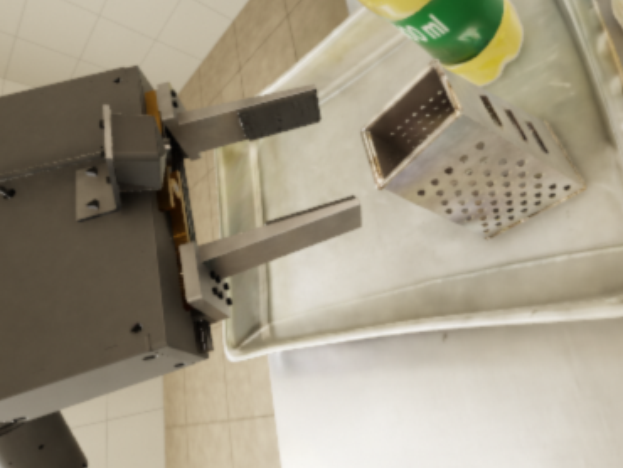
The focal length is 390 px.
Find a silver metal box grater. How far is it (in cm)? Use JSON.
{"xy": [458, 132], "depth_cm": 19.4}
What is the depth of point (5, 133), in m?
0.191
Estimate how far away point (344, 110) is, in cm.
47.2
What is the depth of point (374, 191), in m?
0.422
